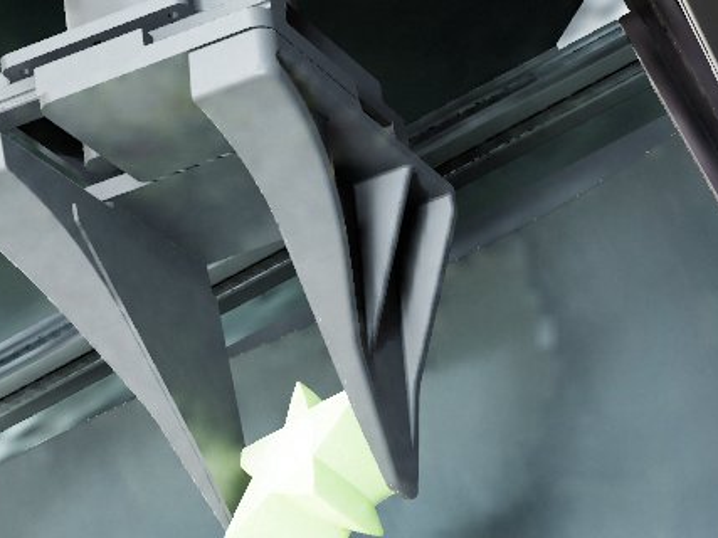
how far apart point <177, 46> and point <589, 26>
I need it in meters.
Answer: 0.362 meters
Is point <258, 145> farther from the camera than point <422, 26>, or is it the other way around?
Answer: Point <422, 26>
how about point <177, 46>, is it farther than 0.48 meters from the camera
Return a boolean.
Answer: True
